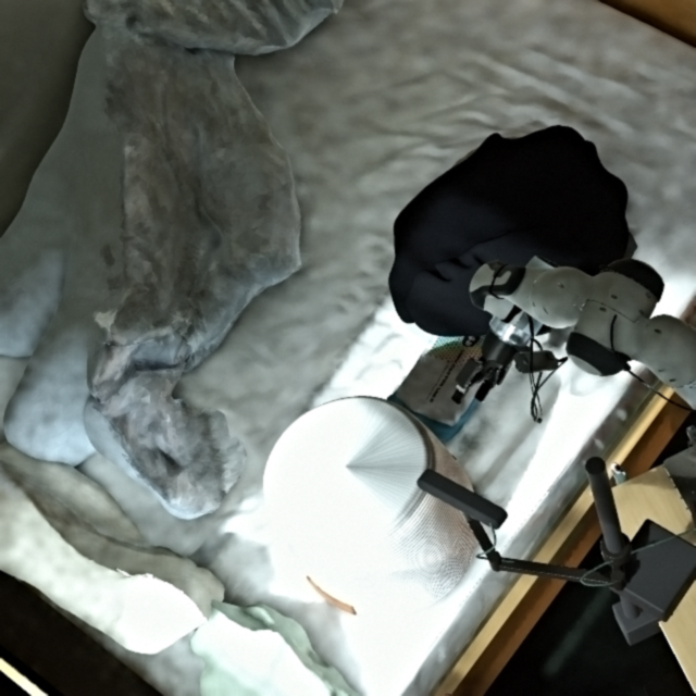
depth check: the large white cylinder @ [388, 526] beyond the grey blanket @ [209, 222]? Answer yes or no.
No
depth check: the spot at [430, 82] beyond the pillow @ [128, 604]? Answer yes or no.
Yes
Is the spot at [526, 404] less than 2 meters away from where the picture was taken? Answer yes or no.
No
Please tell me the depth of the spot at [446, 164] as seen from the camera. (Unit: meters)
4.41
